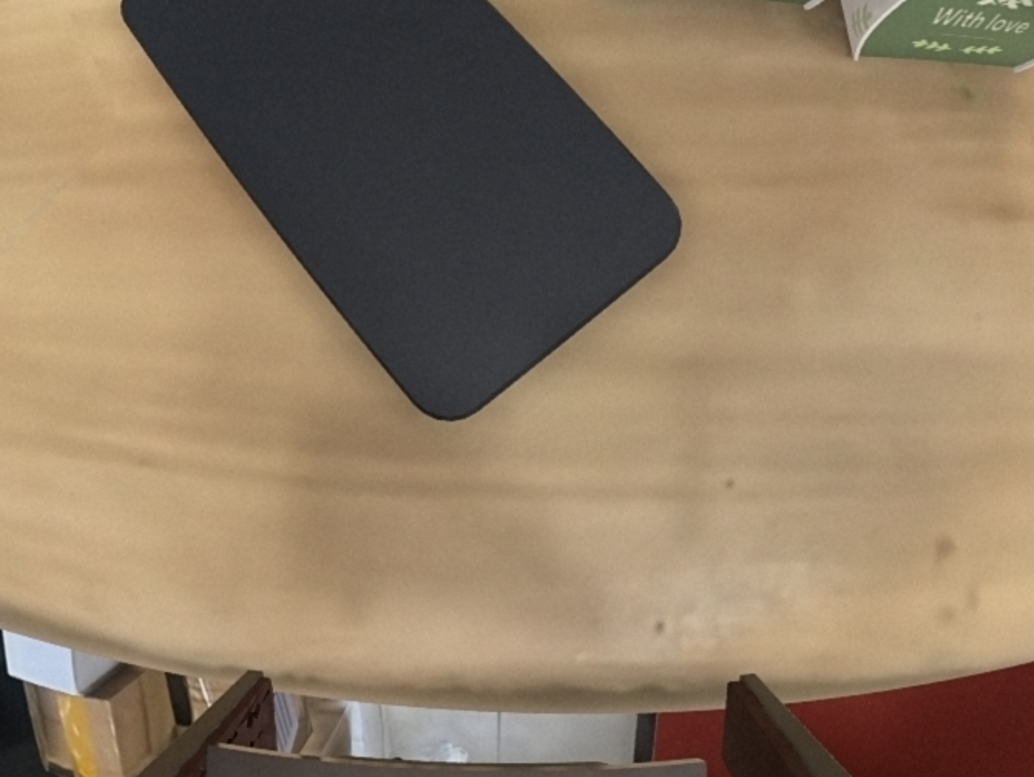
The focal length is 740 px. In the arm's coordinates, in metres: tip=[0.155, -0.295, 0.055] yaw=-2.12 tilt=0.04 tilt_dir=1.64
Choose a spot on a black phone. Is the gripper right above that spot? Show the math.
Black phone: at (476, 173)
Going straight down, the gripper lands at: (511, 628)
Gap right in the picture ≈ -0.009 m
Gap up in the picture ≈ 0.126 m
Picture right, in the arm's axes = (cos(yaw), sin(yaw)) = (cos(-2.12), sin(-2.12)) = (-0.522, -0.853)
Picture up, in the arm's axes = (-sin(yaw), cos(yaw)) = (0.853, -0.522)
Move = gap right × picture right + gap up × picture up = -0.009 × (-0.522, -0.853) + 0.126 × (0.853, -0.522) = (0.112, -0.058) m
Target = tip + move = (0.155, -0.295) + (0.112, -0.058) = (0.267, -0.353) m
Distance to move = √(0.112² + (-0.058)²) = 0.126 m
Lined up (within 0.02 m)? 0.126 ≥ 0.02, so no
